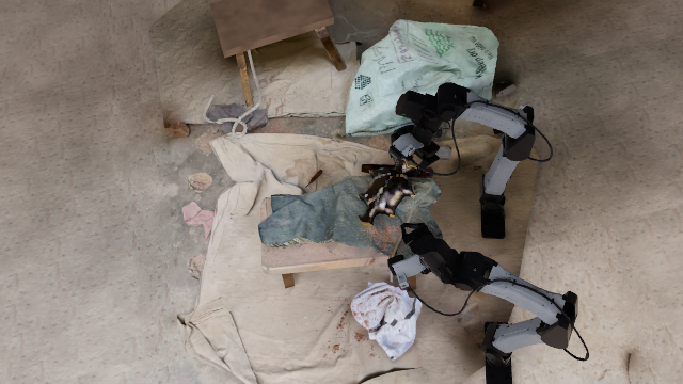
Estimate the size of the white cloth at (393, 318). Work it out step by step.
Actual size ≈ 19.3 cm
Opposite edges: (364, 289), (414, 339)
Apparent size = √((414 - 364)² + (339 - 289)²) = 71 px
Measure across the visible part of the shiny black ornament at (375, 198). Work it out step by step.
Actual size ≈ 19.5 cm
Opposite edges: (357, 217), (408, 166)
Apparent size = √((408 - 357)² + (217 - 166)²) = 72 px
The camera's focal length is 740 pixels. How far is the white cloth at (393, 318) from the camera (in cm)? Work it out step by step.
Distance from the camera = focal length · actual size / apparent size = 740 · 19.3 / 71 = 201.2 cm
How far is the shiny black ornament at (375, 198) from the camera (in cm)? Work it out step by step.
Distance from the camera = focal length · actual size / apparent size = 740 · 19.5 / 72 = 200.4 cm
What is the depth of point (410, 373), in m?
2.041
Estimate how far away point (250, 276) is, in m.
2.221
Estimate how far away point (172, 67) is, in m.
2.675
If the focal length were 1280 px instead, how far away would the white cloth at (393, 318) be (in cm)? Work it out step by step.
Distance from the camera = focal length · actual size / apparent size = 1280 · 19.3 / 71 = 347.9 cm
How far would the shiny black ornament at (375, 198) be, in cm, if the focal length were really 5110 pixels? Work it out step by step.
Distance from the camera = focal length · actual size / apparent size = 5110 · 19.5 / 72 = 1384.0 cm
